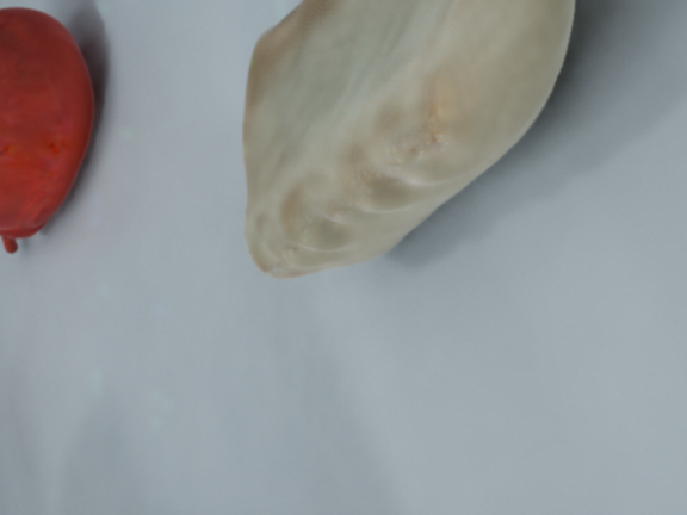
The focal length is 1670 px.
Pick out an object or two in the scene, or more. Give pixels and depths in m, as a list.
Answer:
- red pear shaped fruit (6, 106): 0.596 m

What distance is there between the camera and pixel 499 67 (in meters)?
0.305

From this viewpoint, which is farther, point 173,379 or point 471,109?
point 173,379

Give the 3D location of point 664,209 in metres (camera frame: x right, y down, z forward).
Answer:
(0.062, -0.009, 0.319)

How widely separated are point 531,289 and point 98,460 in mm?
267

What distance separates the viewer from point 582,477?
0.334 m

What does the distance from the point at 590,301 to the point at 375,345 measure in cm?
8.9

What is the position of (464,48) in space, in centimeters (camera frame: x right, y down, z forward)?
(2.2, -3.8, 30.6)

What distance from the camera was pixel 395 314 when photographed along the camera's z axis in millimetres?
408

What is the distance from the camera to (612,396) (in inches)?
12.92

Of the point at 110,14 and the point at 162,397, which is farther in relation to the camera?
the point at 110,14

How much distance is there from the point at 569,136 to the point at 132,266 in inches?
9.99

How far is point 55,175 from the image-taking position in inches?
24.35

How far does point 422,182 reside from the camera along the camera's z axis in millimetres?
338

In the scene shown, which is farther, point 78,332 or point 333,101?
point 78,332

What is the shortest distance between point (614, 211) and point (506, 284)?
40 millimetres

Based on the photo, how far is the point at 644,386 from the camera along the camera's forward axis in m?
0.320

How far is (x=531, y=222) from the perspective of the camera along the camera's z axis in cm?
35.9
